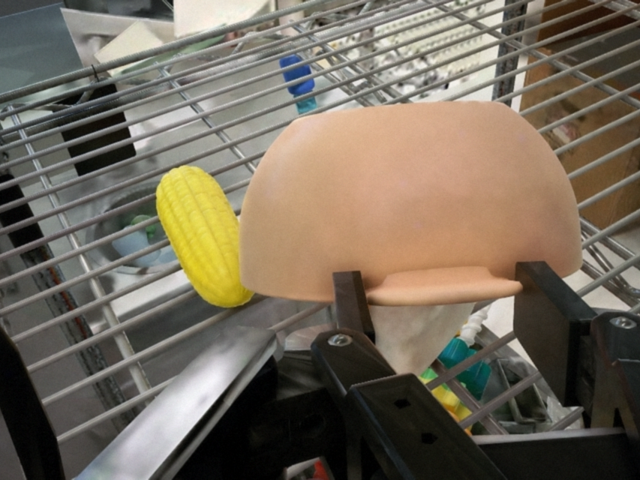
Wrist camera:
- Can you tell if the yellow toy corn at (183, 218) is more than 10 centimeters away from the camera? (Y/N)
= Y
- What's the camera's distance to the bowl at (463, 233)? Report lengths in centimeters. Leave out the unit.
= 16.5
- Depth-wise, the spot at pixel (531, 264) or the spot at pixel (294, 403): which comes first?
= spot at pixel (294, 403)
- Determine the distance from the yellow toy corn at (183, 218) to the bowl at (463, 233). Report lengths in centimeters. Leave out the unit.
= 15.2
- When you look at this photo, can you tell me which of the two, the spot at pixel (116, 427) or the spot at pixel (57, 197), is positioned farther away from the camera that took it?
= spot at pixel (116, 427)
- Give me the depth of the spot at pixel (253, 250). Report lengths in centimeters. Leave out the unit.
= 19.4
